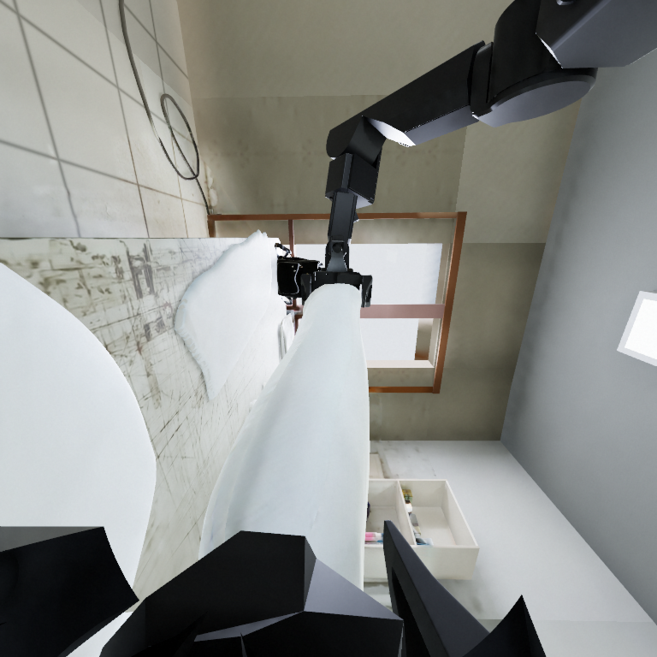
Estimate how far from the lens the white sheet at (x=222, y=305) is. About 708 mm
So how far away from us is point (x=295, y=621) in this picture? About 13 mm
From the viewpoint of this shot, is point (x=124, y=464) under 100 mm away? No
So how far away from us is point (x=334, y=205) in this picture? About 596 mm
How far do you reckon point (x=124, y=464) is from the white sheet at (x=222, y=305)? About 502 mm
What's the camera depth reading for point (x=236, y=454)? About 97 mm
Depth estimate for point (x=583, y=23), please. About 242 mm
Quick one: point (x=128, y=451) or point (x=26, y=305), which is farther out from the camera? Point (x=128, y=451)
